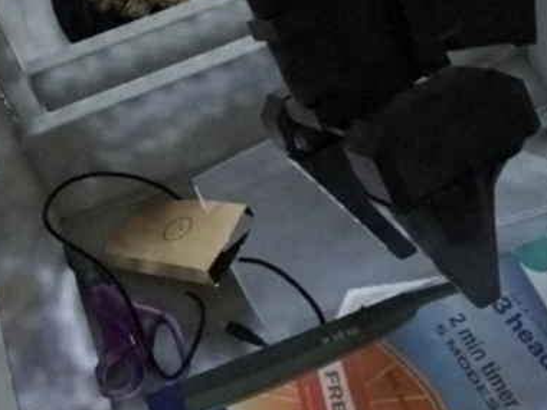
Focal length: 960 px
(1) From the camera, how far is the spot at column 421, row 301 (centimeters)? Digits only.
Solution: 47.7
(2) is the spot at column 43, row 354 more distant from the lens than the spot at column 161, row 255
Solution: No
(3) What's the distance from my viewpoint to the spot at column 327, row 169 (centimeters)? Digits only.
Solution: 48.7
(4) Range to the spot at column 256, row 107 (centimeters)? Digits only.
Solution: 60.7
(5) Please tell me the depth of the spot at column 23, row 131 as seen from the camera. Report lengths in centimeters. Digits only.
Solution: 56.8
(6) Find the distance between the spot at column 186, row 387 and the camera. Report lengths in centimeters. Digits only.
Solution: 46.0
(7) How far is the spot at column 421, row 301 from the spot at column 23, row 131 (centimeters)? Digits only.
Solution: 25.6
